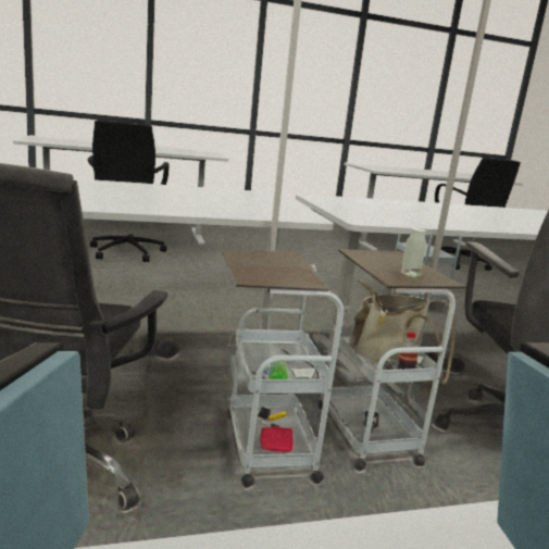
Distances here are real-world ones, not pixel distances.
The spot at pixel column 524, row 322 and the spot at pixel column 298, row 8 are 4.1 ft apart.
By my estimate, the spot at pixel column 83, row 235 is 3.7 ft from the camera.
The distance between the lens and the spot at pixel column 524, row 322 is 5.5 ft.
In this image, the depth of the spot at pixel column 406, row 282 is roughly 5.3 ft.
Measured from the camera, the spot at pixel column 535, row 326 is 5.5 ft away.
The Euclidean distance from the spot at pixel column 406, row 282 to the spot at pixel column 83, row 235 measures 3.2 ft.
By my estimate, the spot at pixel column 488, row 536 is 1.5 ft from the camera.
